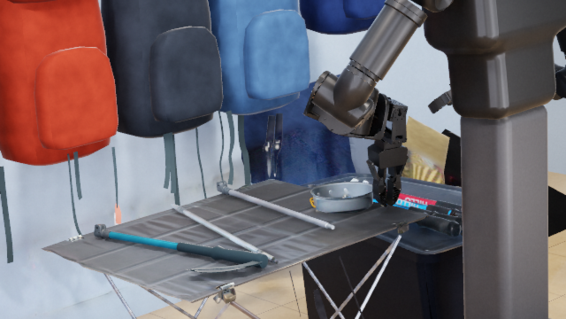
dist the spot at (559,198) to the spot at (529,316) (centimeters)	170
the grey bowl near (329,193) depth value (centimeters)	338
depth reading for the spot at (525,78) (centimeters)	295
